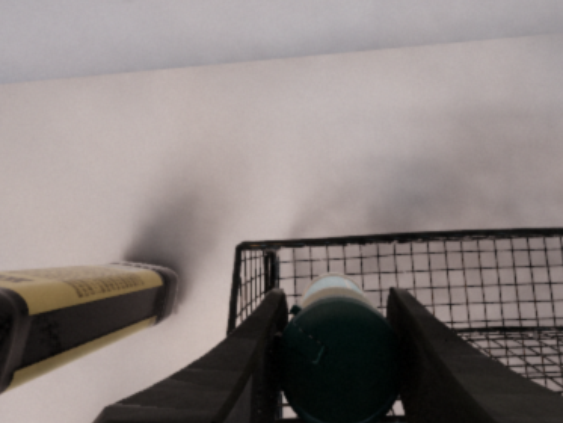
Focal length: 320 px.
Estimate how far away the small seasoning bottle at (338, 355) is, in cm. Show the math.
Real span ~ 3.5 cm
Edges: (286, 398), (386, 318)
Span in pixels = sqrt((386 - 286)**2 + (398 - 318)**2) = 128 px
Depth = focal length * real span / span in pixels = 320 * 3.5 / 128 = 8.8 cm
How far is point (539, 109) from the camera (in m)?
0.30
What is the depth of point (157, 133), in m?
0.31
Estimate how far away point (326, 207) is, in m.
0.29
